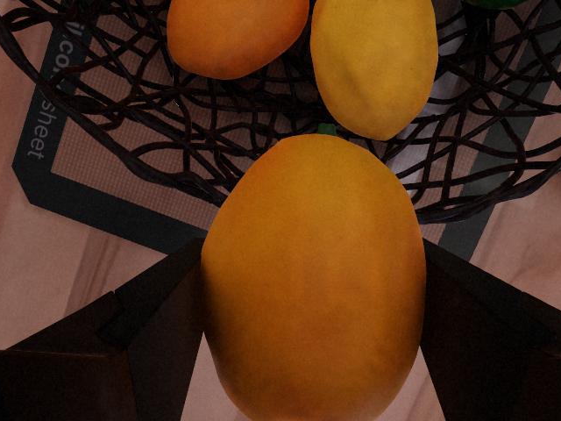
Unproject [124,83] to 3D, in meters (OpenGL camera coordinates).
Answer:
(-0.098, 0.079, -0.271)

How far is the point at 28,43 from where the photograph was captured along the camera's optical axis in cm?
27.3

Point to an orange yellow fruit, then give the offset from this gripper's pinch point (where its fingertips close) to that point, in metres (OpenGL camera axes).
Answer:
(317, 262), offset (0.000, 0.004, 0.036)

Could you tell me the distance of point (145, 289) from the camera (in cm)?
7.6

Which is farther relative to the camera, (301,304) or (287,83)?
(287,83)

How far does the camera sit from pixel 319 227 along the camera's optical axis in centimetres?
7.5

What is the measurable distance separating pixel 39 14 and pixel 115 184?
119 mm

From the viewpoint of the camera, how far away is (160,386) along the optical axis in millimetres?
73

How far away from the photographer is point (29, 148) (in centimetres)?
27.9

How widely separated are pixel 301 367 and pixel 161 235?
0.22 meters

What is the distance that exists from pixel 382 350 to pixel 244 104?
0.22 m

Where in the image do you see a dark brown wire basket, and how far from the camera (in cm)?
(38,15), 17.9 cm

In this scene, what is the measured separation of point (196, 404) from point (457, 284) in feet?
0.88

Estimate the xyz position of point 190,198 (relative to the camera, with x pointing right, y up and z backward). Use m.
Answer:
(-0.058, 0.008, -0.279)

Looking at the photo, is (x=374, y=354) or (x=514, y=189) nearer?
(x=374, y=354)

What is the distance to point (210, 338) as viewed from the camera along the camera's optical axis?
3.55 inches

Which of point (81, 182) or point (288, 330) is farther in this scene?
point (81, 182)

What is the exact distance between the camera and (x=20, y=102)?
0.911 ft

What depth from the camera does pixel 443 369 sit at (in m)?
0.09
